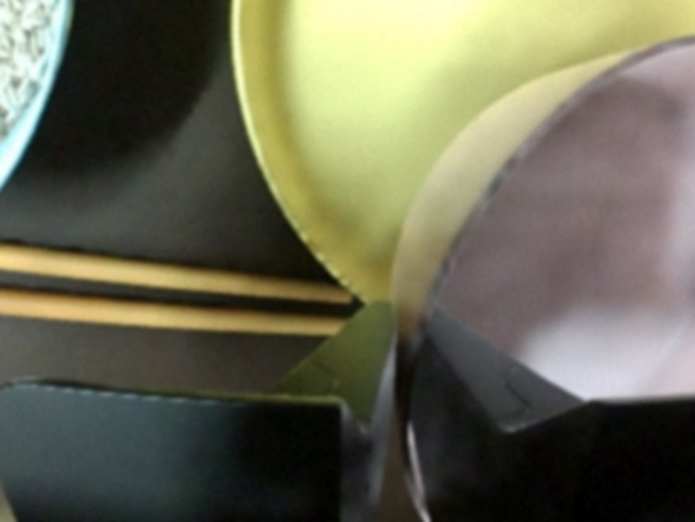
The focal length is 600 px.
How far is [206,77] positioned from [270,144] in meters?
0.027

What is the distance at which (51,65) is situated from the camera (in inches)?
3.80

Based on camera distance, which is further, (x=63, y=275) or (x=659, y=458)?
(x=63, y=275)

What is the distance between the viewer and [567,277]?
14.2cm

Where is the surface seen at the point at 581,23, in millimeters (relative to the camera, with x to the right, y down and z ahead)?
(70, -71, 159)

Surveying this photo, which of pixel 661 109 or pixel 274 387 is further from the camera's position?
pixel 661 109

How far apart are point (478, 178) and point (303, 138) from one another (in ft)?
0.265

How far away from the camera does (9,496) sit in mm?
43

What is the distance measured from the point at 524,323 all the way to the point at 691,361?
5.6 cm

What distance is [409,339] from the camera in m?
0.086

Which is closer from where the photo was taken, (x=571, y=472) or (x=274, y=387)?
(x=571, y=472)

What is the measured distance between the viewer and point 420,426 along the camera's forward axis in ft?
0.306

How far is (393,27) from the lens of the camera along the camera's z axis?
0.493 feet

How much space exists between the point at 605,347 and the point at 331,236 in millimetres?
82

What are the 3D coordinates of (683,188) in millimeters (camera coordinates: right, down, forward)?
(89, -19, 140)

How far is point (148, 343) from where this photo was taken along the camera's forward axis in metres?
0.174

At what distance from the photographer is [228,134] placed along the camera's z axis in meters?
0.156

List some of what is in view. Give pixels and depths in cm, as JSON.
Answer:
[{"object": "wooden chopstick", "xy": [63, 258], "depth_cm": 15.3}]
